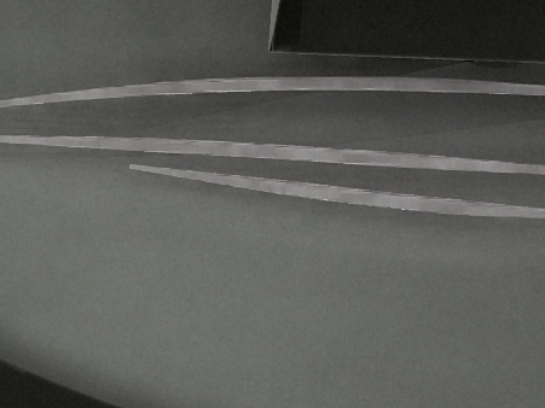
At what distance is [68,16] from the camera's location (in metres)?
0.211

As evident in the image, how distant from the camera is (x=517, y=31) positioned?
0.167 metres

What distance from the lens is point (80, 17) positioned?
0.693ft

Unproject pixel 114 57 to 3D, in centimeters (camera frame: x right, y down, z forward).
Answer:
(-2.4, -2.3, 20.7)

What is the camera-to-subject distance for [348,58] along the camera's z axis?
206 millimetres

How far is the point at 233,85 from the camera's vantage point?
7.48 inches

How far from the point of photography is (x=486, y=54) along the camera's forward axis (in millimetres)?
171

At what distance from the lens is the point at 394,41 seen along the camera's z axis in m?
0.170

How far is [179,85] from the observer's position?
0.190 m

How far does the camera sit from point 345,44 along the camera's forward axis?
17.1 centimetres
